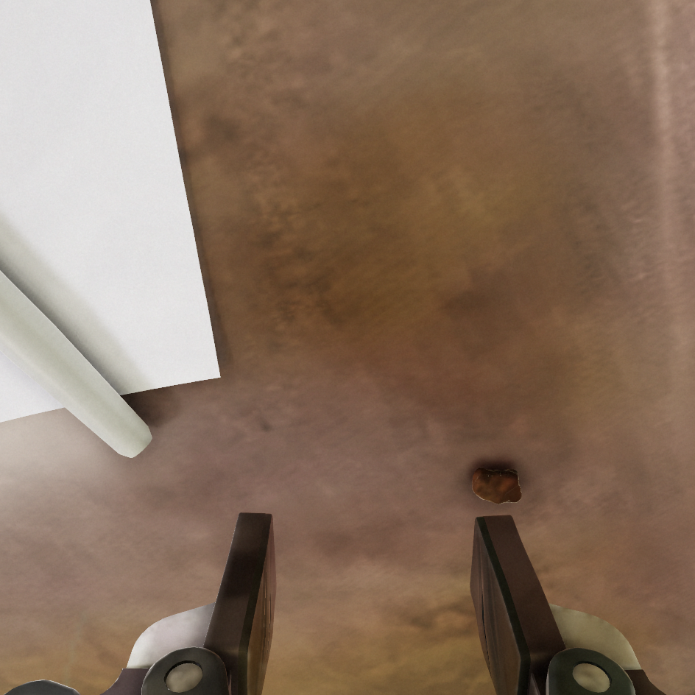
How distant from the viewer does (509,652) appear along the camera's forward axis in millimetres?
105

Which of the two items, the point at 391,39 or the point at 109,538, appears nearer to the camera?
the point at 391,39

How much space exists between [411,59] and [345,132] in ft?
0.084

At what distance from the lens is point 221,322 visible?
192 millimetres

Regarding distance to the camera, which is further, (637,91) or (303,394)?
(303,394)

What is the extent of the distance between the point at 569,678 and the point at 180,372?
0.141 meters

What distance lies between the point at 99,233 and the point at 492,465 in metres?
0.146

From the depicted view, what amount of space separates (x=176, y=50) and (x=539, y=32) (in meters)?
0.096

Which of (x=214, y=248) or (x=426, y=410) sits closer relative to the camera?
(x=214, y=248)

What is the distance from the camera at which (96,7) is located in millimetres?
158

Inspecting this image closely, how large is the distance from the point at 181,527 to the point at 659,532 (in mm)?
173

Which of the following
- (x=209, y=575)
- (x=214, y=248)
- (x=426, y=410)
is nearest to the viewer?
(x=214, y=248)

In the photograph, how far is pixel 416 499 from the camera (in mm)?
218

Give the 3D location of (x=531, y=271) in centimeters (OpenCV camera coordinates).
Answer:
(5.6, -2.3, 18.8)

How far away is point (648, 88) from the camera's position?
0.169m

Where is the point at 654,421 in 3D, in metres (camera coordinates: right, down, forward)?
(0.103, 0.025, 0.208)

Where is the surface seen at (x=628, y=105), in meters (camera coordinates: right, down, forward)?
(0.077, -0.066, 0.171)

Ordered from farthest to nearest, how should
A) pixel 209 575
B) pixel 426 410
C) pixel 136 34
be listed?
pixel 209 575 → pixel 426 410 → pixel 136 34

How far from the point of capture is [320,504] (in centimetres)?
21.8

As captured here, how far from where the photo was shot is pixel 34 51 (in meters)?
0.162

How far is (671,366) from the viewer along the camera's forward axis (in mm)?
200

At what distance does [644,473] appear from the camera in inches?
8.47

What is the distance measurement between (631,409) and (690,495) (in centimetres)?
4.3
